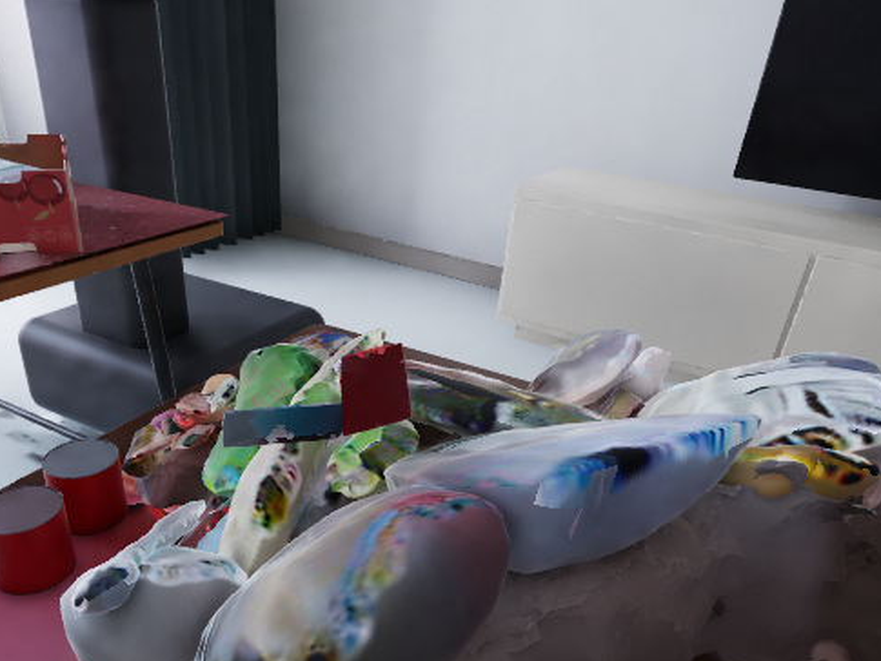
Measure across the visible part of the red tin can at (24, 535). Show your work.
Real size ≈ 9.5 cm
Edge pixels: (13, 486), (37, 593)
Apparent size = √((37 − 13)² + (593 − 486)²) = 110 px
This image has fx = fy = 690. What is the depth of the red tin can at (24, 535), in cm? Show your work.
Distance from the camera = focal length × real size / apparent size = 690 × 9.5 / 110 = 59.6 cm
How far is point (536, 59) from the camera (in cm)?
207.9
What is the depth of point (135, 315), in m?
1.237
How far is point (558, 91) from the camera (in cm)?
208.3
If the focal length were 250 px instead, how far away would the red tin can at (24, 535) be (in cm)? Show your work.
Distance from the camera = focal length × real size / apparent size = 250 × 9.5 / 110 = 21.6 cm
